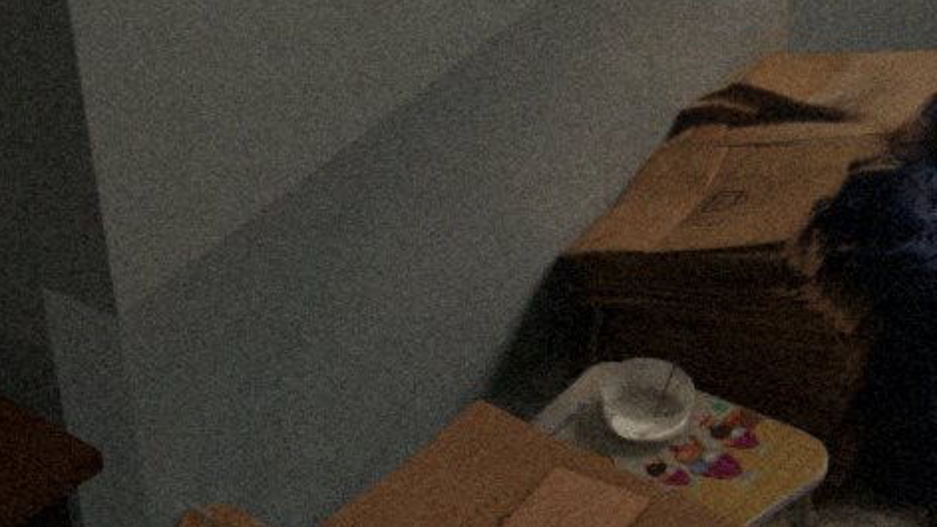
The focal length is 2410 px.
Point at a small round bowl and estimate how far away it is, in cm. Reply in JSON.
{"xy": [629, 382], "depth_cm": 319.5}
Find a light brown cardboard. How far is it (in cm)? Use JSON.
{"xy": [575, 502], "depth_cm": 301.5}
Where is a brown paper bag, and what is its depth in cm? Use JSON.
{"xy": [494, 466], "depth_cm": 310.1}
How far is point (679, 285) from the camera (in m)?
3.319
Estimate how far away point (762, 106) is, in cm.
363.3
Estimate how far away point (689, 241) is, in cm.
330.2
